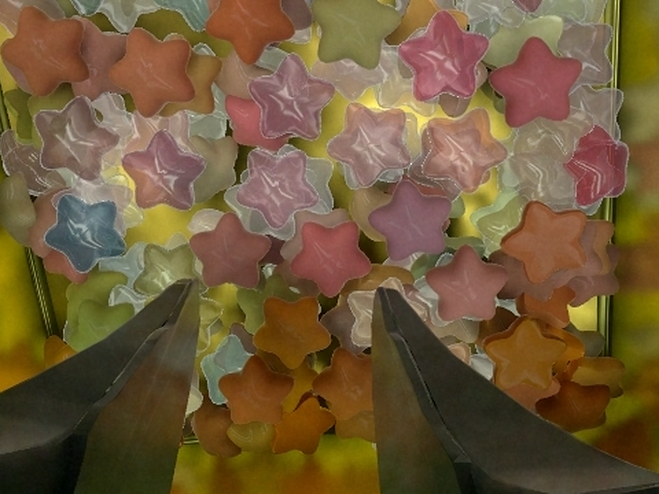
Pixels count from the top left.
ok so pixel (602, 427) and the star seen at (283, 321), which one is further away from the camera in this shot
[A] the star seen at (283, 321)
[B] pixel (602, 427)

B

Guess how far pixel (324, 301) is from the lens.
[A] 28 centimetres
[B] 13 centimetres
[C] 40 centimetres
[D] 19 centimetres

D

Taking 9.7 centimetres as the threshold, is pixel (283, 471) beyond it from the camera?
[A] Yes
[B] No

A

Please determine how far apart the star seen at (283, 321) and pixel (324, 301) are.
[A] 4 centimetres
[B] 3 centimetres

B

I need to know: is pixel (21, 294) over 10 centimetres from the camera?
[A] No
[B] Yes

B

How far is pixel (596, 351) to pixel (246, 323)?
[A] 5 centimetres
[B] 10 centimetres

B

